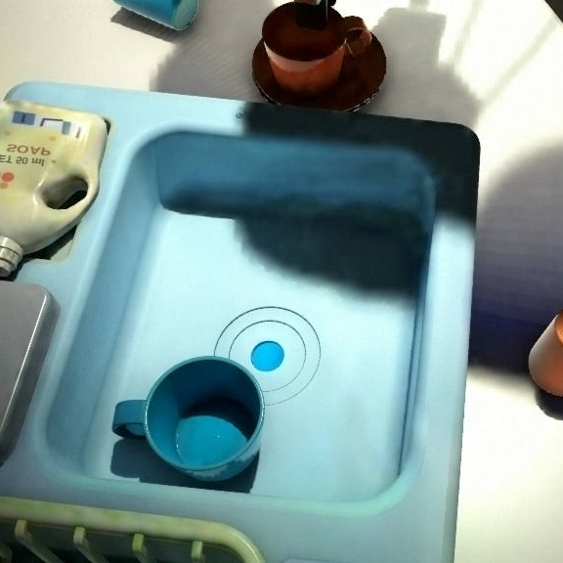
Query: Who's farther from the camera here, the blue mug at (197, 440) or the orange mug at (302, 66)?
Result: orange mug
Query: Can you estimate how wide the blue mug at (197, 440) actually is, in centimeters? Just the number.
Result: 6
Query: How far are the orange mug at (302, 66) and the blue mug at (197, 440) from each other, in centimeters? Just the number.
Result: 26
